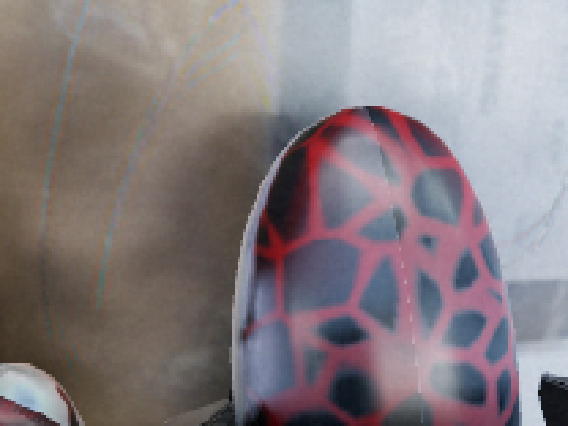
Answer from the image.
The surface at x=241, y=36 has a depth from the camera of 10.0 centimetres.
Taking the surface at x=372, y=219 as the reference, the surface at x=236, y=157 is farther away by 4.1 centimetres.
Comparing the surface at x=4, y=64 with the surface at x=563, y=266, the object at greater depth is the surface at x=563, y=266.
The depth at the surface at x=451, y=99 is 10.9 centimetres.
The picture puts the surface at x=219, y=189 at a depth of 10.8 centimetres.
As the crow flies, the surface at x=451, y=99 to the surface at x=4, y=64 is 9.6 centimetres.
